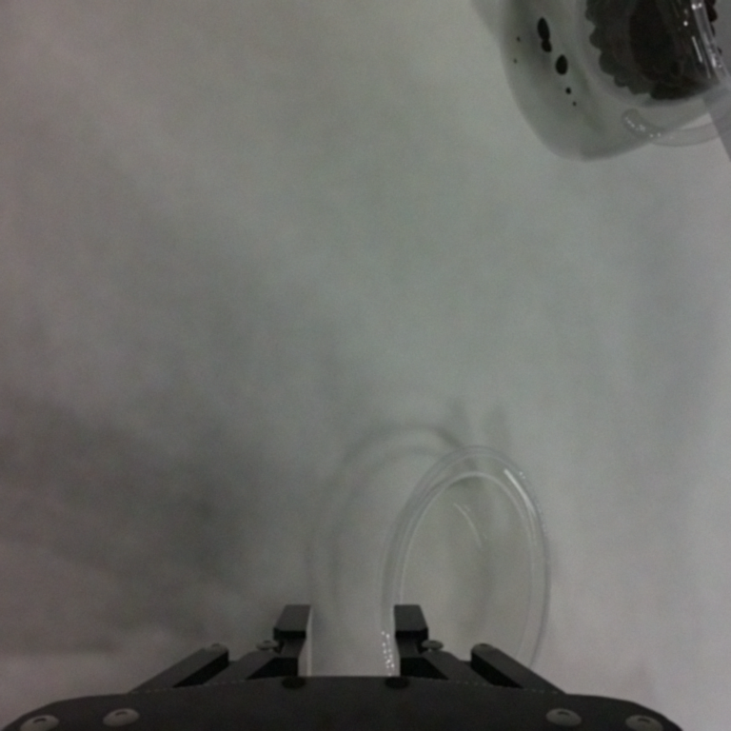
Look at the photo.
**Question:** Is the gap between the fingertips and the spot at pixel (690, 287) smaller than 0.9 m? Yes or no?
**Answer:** yes

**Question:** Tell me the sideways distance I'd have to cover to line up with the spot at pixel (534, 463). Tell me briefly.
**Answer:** Probably 0.078 m to the right.

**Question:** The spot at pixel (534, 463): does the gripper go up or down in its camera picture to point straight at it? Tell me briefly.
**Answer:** Should be up.

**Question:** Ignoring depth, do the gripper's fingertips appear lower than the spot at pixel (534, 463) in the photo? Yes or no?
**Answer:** Yes.

